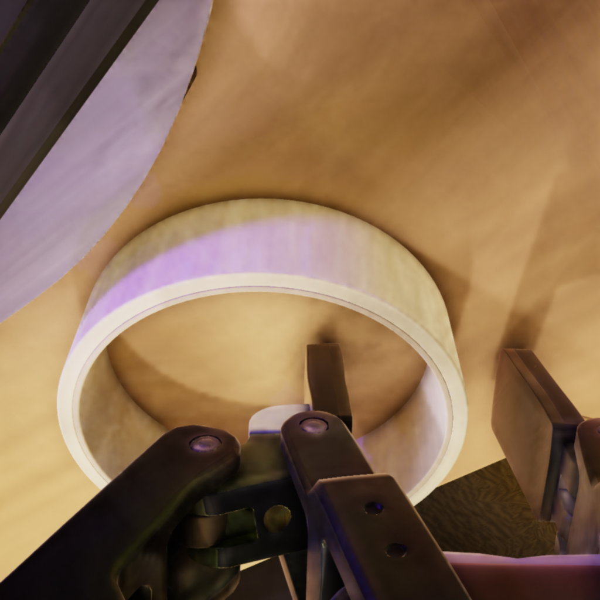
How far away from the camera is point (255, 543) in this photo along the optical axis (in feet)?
0.391

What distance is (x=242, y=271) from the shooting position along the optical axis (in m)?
0.125

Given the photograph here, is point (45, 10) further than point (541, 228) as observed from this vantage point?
No

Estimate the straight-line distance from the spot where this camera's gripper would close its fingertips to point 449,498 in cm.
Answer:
137.0

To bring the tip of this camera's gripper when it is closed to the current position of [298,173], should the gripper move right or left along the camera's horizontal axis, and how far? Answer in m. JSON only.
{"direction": "left", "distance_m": 0.028}

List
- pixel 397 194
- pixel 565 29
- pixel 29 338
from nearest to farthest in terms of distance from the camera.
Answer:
pixel 565 29 < pixel 397 194 < pixel 29 338

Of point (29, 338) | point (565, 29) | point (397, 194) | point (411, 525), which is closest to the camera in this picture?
point (411, 525)

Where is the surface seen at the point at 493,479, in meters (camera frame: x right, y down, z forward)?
(0.382, 0.353, 1.417)

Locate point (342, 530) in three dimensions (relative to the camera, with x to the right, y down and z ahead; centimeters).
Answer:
(0.5, 2.9, 9.0)

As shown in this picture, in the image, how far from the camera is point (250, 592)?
0.267 metres

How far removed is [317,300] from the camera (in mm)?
161

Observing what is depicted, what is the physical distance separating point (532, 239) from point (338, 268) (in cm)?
4.7

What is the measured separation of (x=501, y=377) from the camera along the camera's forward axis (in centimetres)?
16.4

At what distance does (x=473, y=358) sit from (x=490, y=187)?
1.85 inches

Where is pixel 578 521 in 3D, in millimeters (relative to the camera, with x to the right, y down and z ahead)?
(45, 36, 116)

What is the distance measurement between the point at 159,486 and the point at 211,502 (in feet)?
0.039

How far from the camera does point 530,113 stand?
0.132m

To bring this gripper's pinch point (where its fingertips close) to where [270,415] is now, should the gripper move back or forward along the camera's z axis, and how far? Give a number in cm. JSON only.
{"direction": "back", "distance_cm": 3.3}

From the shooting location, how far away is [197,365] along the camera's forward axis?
0.569 ft

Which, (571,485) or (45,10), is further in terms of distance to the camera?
(571,485)

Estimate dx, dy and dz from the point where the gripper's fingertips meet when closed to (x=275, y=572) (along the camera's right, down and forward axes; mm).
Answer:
(-36, 81, 95)

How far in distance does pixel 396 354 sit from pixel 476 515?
4.703 ft

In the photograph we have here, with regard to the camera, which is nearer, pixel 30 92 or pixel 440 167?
pixel 30 92

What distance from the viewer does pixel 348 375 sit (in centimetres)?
17.5

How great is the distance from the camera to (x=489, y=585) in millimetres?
91

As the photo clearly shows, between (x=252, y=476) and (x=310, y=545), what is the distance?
0.018 m

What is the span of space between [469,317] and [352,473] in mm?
66
